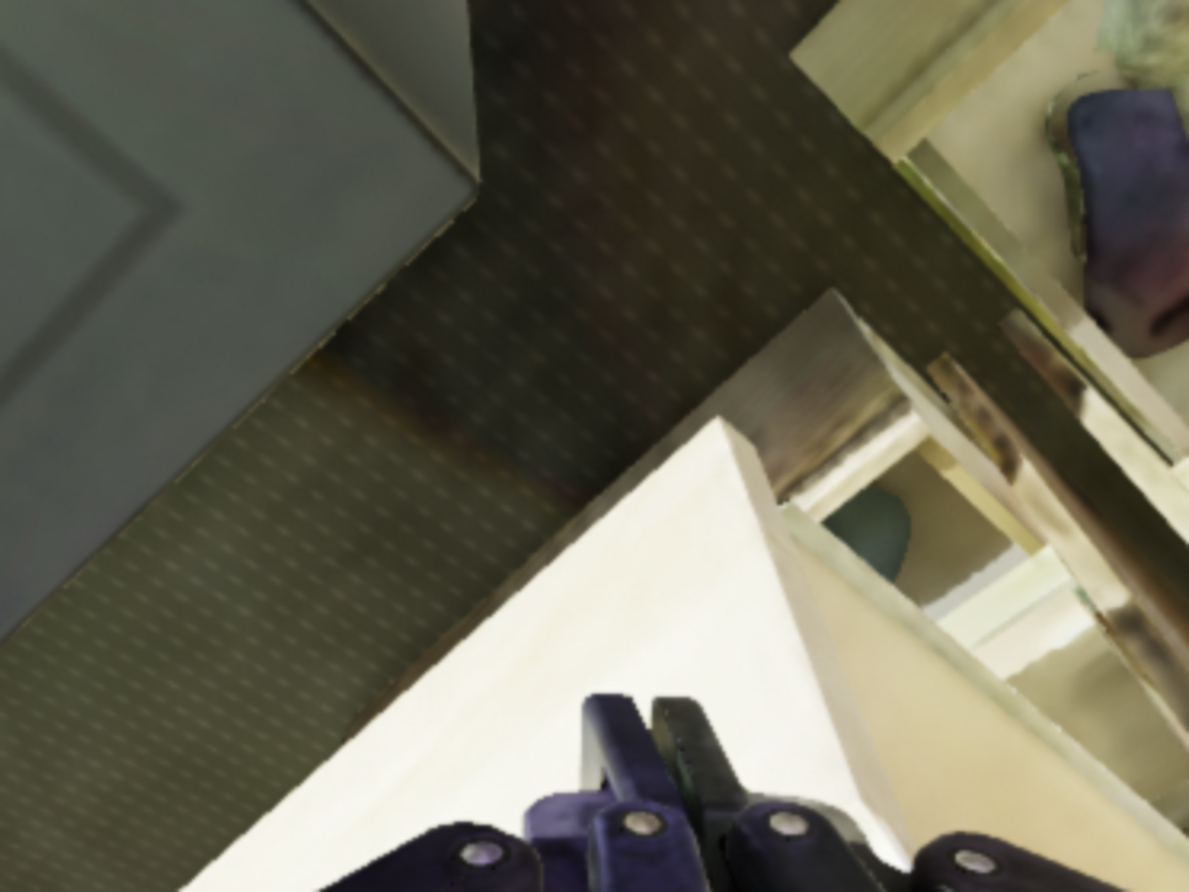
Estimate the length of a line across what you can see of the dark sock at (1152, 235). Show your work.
True size ≈ 18.4 cm
Endpoints: (1140, 89), (1163, 351)
Apparent size = √((1163 - 1140)² + (351 - 89)²) = 263 px
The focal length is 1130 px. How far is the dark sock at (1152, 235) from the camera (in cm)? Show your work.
Distance from the camera = focal length · true size / apparent size = 1130 · 18.4 / 263 = 79.1 cm
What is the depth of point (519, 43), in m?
0.789
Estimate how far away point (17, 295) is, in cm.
40.8
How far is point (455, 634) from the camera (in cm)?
104.0
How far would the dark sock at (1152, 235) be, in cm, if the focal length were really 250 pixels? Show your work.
Distance from the camera = focal length · true size / apparent size = 250 · 18.4 / 263 = 17.5 cm
